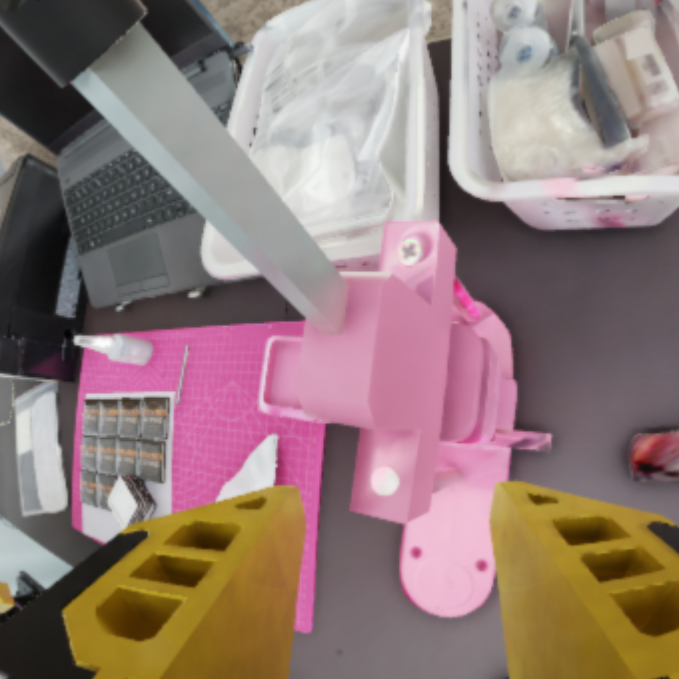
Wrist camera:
1. How would the gripper need to translate, in its own coordinates, for its tips to touch point [466, 100]?
Head 48 mm right, 104 mm up and 243 mm forward.
2. I need the approach-axis distance from the fingertips to the white basket @ [478, 158].
The white basket @ [478, 158]: 237 mm.
3. How far off is the pink badge press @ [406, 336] from the hand's fingertips?
That's about 95 mm.
